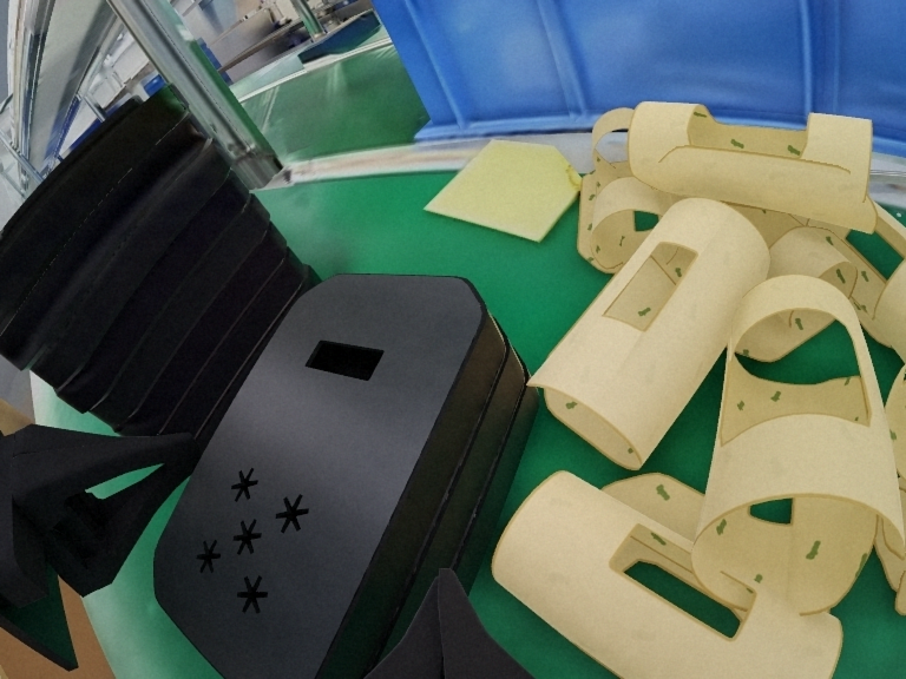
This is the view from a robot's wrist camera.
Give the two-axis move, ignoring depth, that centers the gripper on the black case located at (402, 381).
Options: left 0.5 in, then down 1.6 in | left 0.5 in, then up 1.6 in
left 0.5 in, then up 1.6 in
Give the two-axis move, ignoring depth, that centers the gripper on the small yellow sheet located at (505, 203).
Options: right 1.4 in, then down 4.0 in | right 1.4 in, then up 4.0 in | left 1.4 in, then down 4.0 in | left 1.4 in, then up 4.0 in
right 1.4 in, then up 4.0 in
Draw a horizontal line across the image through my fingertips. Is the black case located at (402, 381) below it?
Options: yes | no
no
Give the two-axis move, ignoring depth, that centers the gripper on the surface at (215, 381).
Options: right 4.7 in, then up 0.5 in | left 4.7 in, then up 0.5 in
left 4.7 in, then up 0.5 in
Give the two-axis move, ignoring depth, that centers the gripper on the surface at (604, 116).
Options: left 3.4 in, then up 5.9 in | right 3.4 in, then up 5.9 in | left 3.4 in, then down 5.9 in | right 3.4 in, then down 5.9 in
right 3.4 in, then up 5.9 in
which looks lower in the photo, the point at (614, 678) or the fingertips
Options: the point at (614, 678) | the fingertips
the point at (614, 678)
